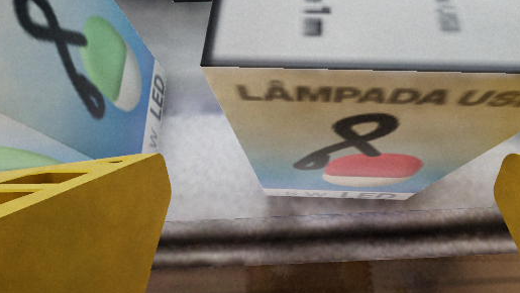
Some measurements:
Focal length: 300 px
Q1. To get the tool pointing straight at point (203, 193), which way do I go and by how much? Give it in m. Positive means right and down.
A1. [-0.051, +0.038]

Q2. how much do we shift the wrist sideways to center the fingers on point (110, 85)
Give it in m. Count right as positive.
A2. -0.075

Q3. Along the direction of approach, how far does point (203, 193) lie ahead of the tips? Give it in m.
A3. 0.035

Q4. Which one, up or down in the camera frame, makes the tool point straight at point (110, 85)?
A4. up

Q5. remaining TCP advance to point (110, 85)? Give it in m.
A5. 0.032

